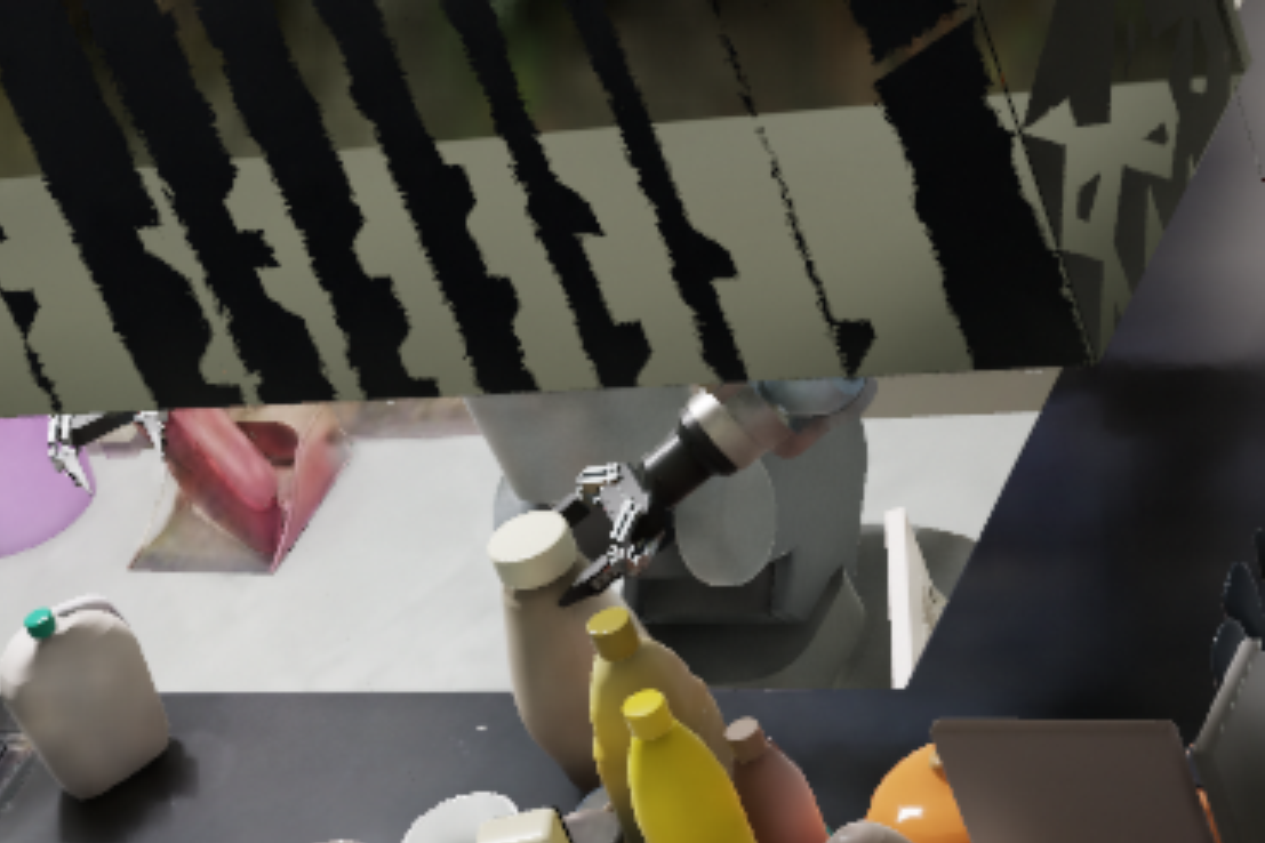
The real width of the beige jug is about 13 cm.
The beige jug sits 403 cm from the camera.
